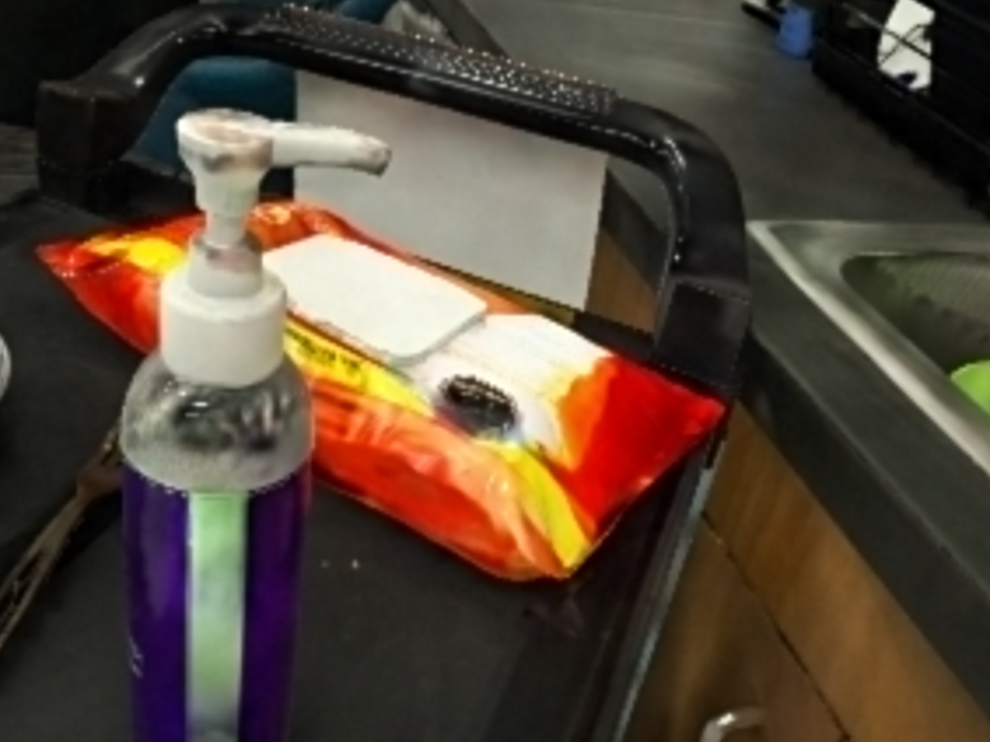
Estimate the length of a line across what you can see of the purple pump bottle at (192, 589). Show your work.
Actual span ≈ 4.3 cm
Endpoints: (125, 589), (299, 589)
Span in the image = 299 - 125 = 174 px
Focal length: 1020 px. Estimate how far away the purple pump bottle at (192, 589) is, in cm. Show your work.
Distance = focal length * actual span / span in the image = 1020 * 4.3 / 174 = 25.2 cm
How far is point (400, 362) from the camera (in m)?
0.45
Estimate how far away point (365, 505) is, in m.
0.43
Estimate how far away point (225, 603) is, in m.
0.25
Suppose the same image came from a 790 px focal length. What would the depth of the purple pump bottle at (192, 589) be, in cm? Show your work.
Distance = focal length * actual span / span in the image = 790 * 4.3 / 174 = 19.5 cm
